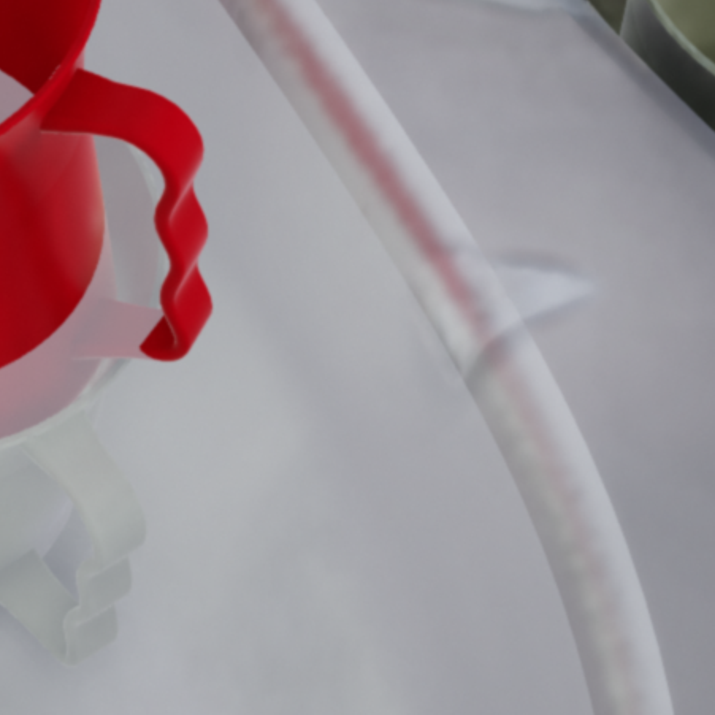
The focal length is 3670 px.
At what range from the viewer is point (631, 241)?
0.623 m

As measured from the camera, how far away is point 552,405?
0.605m

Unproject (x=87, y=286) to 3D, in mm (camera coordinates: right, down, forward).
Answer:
(-46, -12, 621)

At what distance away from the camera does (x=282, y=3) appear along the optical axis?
642mm

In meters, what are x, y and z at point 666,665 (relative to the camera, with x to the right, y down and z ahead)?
(0.049, 0.048, 0.583)

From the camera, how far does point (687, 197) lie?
630mm

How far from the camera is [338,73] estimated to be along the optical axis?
2.084 ft

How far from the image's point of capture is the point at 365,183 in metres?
0.632

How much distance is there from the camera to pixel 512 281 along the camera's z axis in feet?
2.022

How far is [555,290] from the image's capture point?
2.022 ft

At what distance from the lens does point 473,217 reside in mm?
622

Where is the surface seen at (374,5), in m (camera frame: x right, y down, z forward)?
(0.003, -0.062, 0.642)
